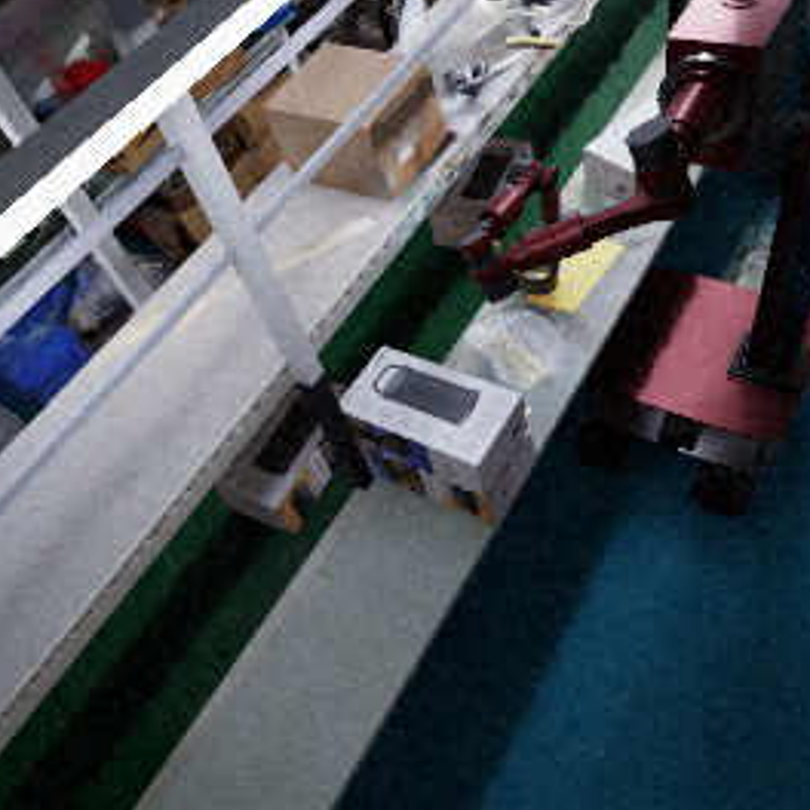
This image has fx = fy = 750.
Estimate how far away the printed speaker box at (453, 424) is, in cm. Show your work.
True size ≈ 37.3 cm
Endpoints: (355, 383), (514, 450)
Size in pixels = sqrt((514 - 355)^2 + (450 - 383)^2) = 173 px
Depth = focal length * true size / size in pixels = 750 * 37.3 / 173 = 161.7 cm
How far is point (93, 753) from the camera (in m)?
1.536
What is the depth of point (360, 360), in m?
2.011
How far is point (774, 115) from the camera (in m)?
1.658
